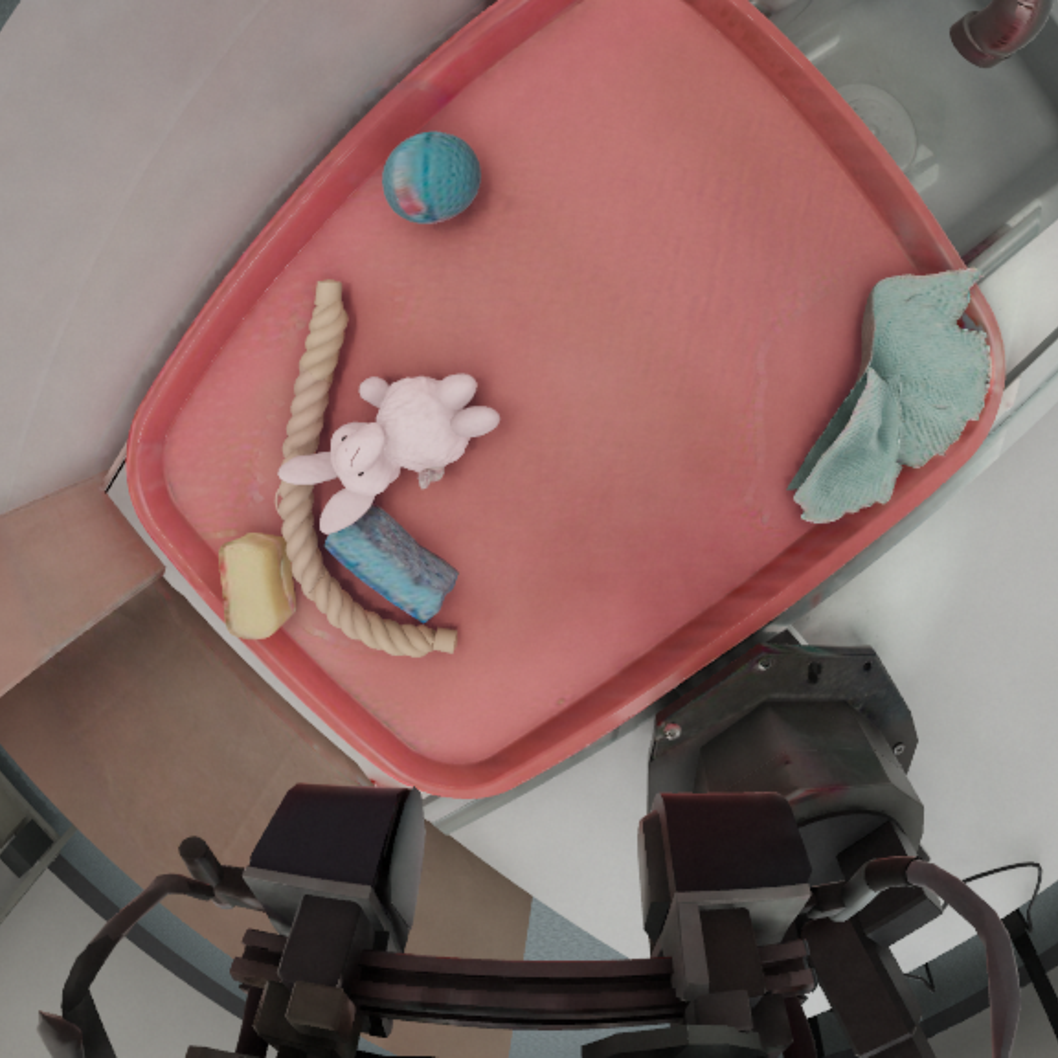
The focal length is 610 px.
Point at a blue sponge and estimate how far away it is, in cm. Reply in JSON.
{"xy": [362, 544], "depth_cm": 28.0}
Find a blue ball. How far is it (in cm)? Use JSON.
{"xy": [412, 182], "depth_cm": 20.5}
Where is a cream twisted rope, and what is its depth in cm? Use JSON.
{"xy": [302, 507], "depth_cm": 28.0}
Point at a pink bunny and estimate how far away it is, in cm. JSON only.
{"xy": [364, 452], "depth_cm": 24.0}
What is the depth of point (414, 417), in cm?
24.7
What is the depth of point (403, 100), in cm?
21.4
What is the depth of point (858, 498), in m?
0.26
